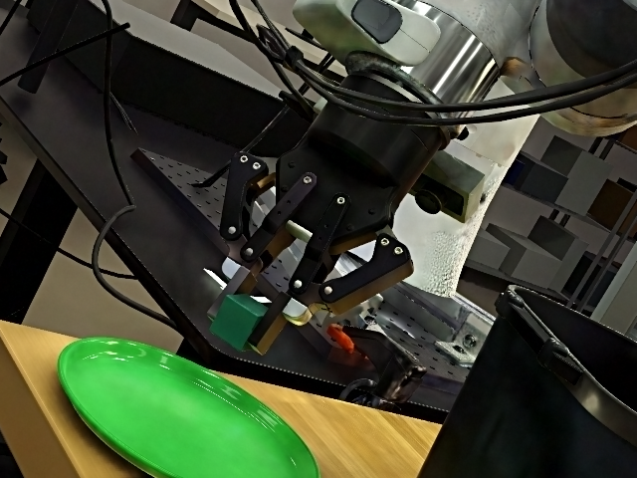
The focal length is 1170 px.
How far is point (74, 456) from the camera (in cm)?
62.2
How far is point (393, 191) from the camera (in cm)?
71.3
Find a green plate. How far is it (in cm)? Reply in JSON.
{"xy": [189, 422], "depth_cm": 71.4}
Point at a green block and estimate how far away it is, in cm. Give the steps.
Position in the image: (236, 325)
Endpoints: (218, 310), (254, 328)
Span in pixels = sqrt((254 - 218)^2 + (328 - 310)^2) = 40 px
Physical span: about 2.6 cm
Depth = focal length * physical span / span in pixels = 1170 * 2.6 / 40 = 76.0 cm
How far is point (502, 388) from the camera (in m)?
0.668
